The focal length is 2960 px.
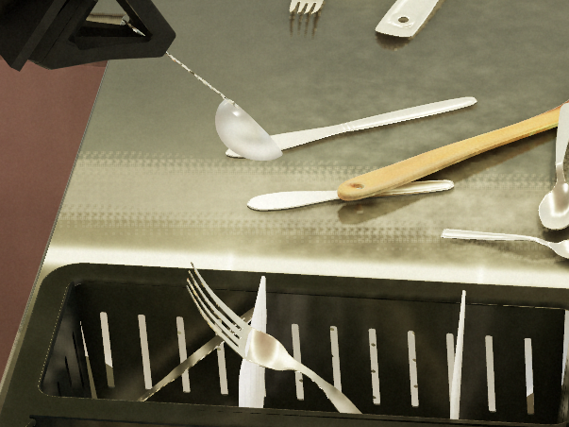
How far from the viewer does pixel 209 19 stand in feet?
7.365

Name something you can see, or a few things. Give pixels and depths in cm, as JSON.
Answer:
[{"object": "silver measuring spoon", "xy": [245, 141], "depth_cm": 155.4}, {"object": "silver ladle", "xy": [413, 9], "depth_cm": 224.4}, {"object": "silver table knife", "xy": [465, 102], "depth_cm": 213.6}]

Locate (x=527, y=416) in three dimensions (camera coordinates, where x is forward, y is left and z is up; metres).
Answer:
(1.525, -0.125, -0.105)

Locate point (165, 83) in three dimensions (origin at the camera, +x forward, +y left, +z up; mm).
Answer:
(2171, 87, 95)

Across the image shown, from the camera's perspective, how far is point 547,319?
150.0 centimetres

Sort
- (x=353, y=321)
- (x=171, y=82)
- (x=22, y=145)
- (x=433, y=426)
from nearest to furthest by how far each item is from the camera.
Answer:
(x=433, y=426) → (x=353, y=321) → (x=171, y=82) → (x=22, y=145)

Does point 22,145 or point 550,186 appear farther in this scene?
point 22,145

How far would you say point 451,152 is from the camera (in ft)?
6.787

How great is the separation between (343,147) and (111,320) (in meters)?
0.589

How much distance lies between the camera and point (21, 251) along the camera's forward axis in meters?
2.411

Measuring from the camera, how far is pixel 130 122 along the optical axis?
2.130 m

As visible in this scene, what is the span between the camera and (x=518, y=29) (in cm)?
222.3

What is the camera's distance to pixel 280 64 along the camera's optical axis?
7.183ft

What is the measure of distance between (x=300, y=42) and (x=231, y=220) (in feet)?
0.775

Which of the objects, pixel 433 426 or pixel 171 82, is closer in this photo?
pixel 433 426

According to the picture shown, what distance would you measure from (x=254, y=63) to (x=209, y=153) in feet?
0.402

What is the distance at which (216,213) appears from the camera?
2.033m

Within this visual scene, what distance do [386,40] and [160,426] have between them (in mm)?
839
